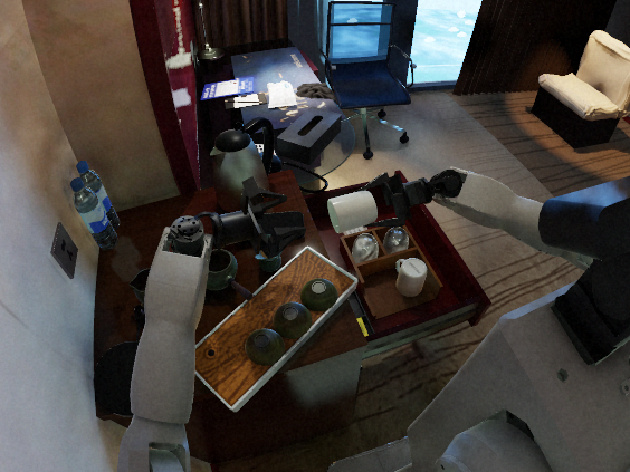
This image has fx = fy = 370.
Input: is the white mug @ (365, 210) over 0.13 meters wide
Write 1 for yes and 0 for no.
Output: 0
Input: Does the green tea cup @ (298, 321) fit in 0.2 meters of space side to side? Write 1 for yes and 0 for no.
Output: 1
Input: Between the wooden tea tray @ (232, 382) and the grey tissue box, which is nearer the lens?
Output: The wooden tea tray is closer to the camera.
